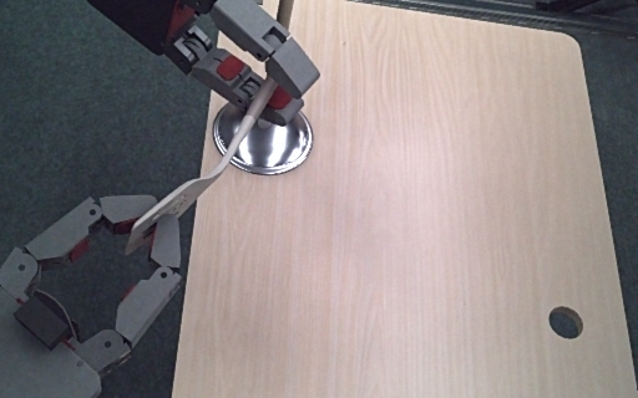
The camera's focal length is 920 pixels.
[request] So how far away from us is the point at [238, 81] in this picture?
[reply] Approximately 0.98 metres
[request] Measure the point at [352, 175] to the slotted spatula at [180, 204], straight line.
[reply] Approximately 0.49 metres
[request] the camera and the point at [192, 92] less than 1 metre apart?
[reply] No
